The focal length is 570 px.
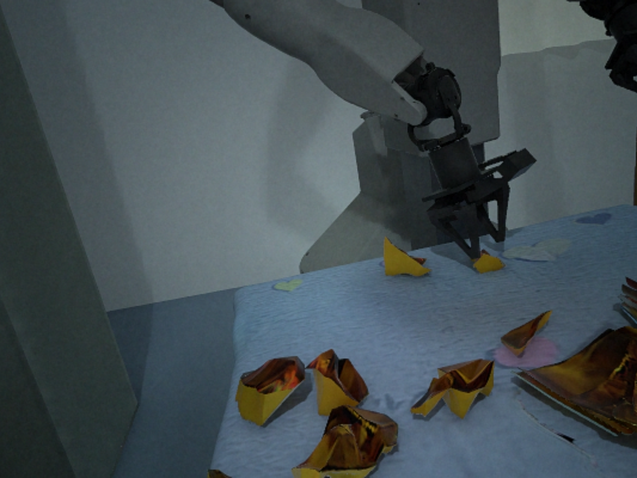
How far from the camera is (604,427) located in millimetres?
448

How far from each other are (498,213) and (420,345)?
0.828 ft

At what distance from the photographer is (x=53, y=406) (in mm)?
1109

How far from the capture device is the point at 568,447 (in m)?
0.46

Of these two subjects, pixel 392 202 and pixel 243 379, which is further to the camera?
pixel 392 202

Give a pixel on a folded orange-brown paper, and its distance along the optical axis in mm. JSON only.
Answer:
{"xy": [338, 392], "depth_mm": 543}

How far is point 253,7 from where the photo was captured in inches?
30.53

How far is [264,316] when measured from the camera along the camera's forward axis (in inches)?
30.65

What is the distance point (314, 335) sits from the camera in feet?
2.29

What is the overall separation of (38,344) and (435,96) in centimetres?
86.2

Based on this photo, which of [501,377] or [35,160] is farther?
[35,160]

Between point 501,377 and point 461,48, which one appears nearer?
point 501,377

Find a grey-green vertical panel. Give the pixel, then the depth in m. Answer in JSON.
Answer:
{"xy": [10, 146], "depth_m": 1.130}

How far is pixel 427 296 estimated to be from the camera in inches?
29.17

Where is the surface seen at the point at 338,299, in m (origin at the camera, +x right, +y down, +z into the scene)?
(0.028, 0.083, 0.781)

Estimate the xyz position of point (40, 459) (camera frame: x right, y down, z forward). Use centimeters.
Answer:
(-49.1, 38.9, 103.0)

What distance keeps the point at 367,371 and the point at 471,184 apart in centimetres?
28.4

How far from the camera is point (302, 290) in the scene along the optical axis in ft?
2.71

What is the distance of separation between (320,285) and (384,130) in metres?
0.40
